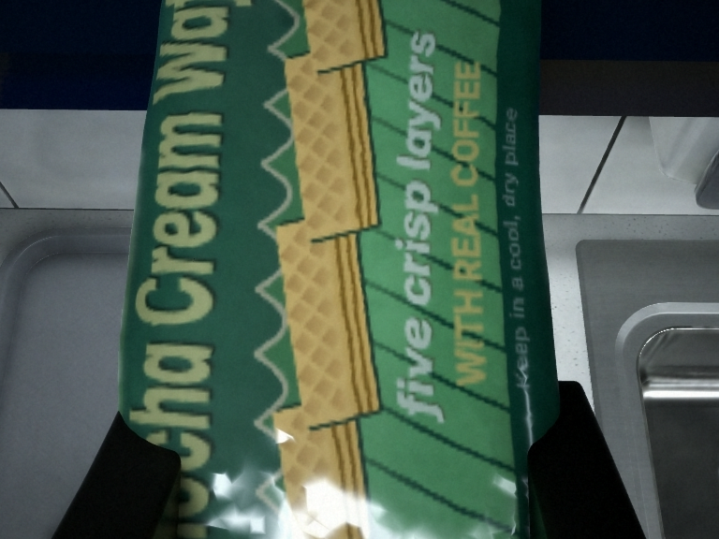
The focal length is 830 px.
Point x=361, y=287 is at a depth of 7 cm.
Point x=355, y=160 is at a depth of 7 cm.
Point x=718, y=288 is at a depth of 85 cm.
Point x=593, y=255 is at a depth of 87 cm.
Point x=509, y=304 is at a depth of 7 cm.
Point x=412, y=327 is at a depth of 7 cm.
